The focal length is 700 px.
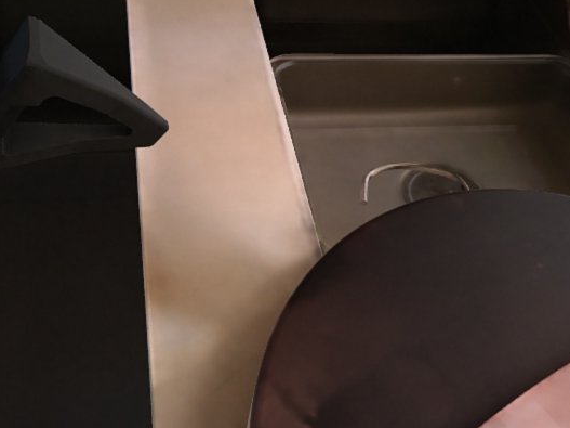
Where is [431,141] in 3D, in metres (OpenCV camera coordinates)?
(0.152, -0.075, 0.718)

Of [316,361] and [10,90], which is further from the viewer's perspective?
[316,361]

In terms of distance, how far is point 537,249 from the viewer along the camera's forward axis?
0.388 metres

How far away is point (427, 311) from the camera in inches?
13.80

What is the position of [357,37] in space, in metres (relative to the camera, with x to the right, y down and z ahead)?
(0.100, -0.242, 0.952)

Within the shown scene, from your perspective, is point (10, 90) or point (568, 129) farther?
point (568, 129)

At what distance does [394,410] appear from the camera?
1.025 ft

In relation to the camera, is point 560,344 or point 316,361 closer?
point 316,361

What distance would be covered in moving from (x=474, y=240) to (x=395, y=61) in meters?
0.325

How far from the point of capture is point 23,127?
0.876ft

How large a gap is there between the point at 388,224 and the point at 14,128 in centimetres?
20.4

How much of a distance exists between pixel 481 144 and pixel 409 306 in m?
0.418

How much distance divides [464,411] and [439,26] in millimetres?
778

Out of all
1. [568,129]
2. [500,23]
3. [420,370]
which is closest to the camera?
[420,370]

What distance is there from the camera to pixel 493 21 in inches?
33.84

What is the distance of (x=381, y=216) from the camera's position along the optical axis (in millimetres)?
391

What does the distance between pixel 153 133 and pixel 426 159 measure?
457 mm

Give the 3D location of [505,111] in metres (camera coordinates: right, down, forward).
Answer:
(0.235, -0.110, 0.735)

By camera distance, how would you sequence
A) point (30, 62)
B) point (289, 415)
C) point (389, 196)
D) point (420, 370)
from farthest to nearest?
1. point (389, 196)
2. point (420, 370)
3. point (289, 415)
4. point (30, 62)

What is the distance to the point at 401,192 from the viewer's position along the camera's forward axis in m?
0.663

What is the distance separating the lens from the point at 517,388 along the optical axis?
32.7 centimetres

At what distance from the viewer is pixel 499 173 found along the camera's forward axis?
2.289 feet

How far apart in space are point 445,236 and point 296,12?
46.7cm
